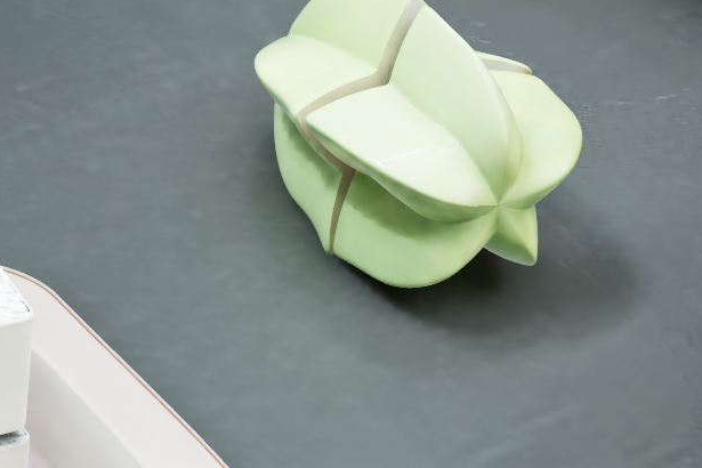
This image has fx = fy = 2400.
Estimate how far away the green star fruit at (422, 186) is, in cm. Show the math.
Real span ≈ 4.5 cm
Endpoints: (366, 272), (499, 70)
Apparent span = sqrt((499 - 366)^2 + (272 - 70)^2) = 242 px
Distance = focal length * real span / apparent span = 2400 * 4.5 / 242 = 44.6 cm
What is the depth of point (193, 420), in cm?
39.5
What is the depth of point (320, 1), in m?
0.456
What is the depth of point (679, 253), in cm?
45.8
